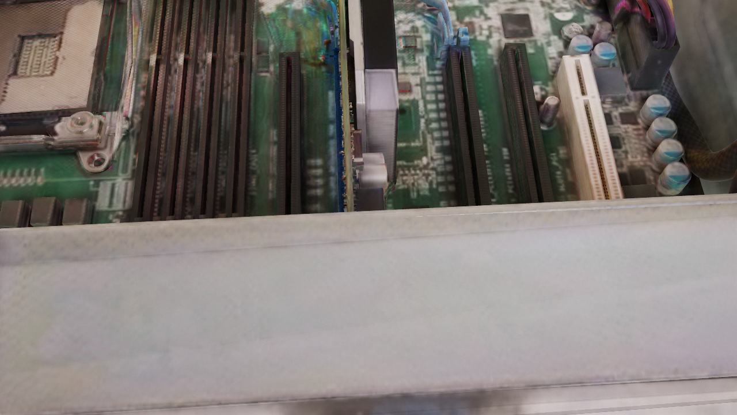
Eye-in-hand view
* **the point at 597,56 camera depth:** 25.7 centimetres
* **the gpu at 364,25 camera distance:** 18.1 centimetres
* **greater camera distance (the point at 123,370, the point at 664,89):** the point at 664,89
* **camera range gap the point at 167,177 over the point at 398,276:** 17.0 centimetres
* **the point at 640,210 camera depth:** 6.7 centimetres
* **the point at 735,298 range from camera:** 6.3 centimetres
